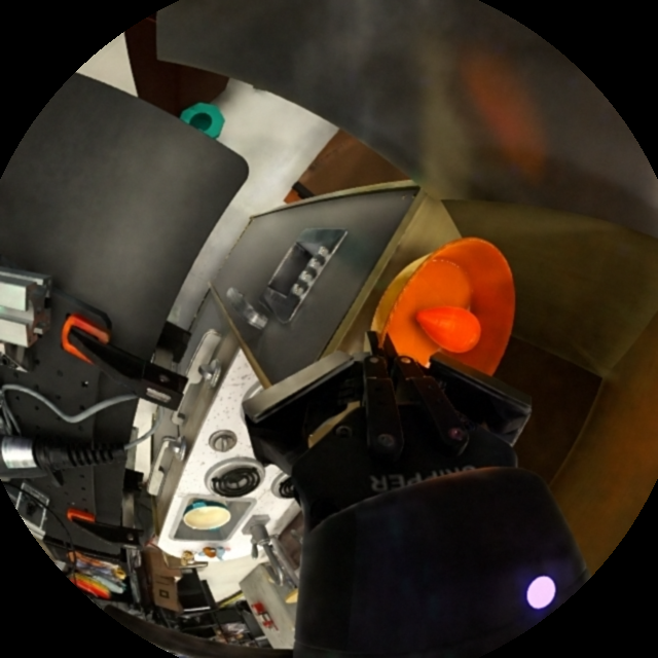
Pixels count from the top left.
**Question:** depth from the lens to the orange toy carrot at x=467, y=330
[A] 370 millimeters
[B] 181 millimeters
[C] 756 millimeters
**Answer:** B

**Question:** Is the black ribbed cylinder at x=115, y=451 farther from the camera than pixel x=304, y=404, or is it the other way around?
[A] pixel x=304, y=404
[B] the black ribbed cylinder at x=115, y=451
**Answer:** B

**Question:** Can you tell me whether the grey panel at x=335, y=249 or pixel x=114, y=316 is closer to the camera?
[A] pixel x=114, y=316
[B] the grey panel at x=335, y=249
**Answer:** A

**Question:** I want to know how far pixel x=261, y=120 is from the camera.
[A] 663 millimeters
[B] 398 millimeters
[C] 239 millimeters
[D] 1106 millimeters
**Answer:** A

